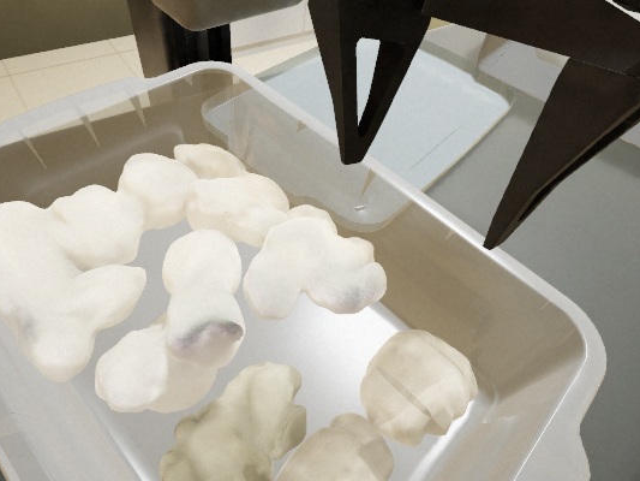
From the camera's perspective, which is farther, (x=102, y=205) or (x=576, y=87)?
(x=102, y=205)

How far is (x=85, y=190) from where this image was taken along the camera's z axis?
320mm

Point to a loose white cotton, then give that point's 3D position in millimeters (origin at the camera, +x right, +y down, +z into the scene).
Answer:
(58, 289), at (-173, 32, 272)

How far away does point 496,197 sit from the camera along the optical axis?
0.490m

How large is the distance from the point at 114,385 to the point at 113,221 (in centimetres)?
12.8

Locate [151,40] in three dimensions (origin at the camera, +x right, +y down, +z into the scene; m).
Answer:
(-0.229, -0.271, 0.559)

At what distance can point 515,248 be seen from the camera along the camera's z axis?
443 mm

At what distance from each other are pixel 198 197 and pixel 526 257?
1.101 ft

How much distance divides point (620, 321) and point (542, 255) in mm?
91

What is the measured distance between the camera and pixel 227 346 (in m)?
0.247

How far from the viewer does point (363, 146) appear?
0.214 metres

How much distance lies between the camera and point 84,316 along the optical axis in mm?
268

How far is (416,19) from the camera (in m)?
0.195

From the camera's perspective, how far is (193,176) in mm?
357

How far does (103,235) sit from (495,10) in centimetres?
28.4

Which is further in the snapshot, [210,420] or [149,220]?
[149,220]

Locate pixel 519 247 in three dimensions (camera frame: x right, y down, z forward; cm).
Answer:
(21.3, 0.7, 44.5)

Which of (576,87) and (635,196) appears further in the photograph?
(635,196)
